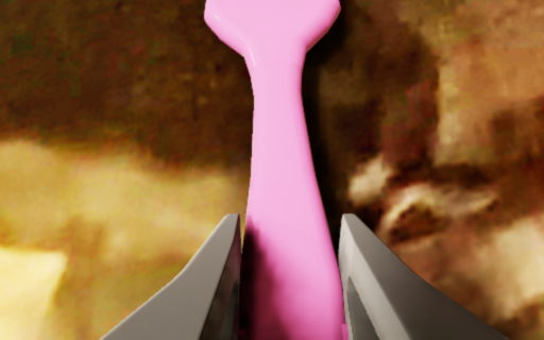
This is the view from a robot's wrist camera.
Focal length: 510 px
If I'm looking through this camera, how far away is point (205, 287)? Reply in plain English.
Depth: 8.1 centimetres.
Please tell me the depth of point (231, 2) as seen from the camera. Reply in plain English.
Depth: 14.2 centimetres.
Straight-line distance, point (231, 2) to point (377, 330)? Reply in plain English.
Straight line: 9.8 centimetres.
Estimate depth: point (200, 293). Reply in plain English.
Roughly 7.9 centimetres from the viewpoint.
Less than 6 centimetres between the lens and point (377, 330)?
No
how much further is point (248, 37) than point (188, 317) from the cam
Reply in plain English.
Point (248, 37) sits 6.7 centimetres further back.
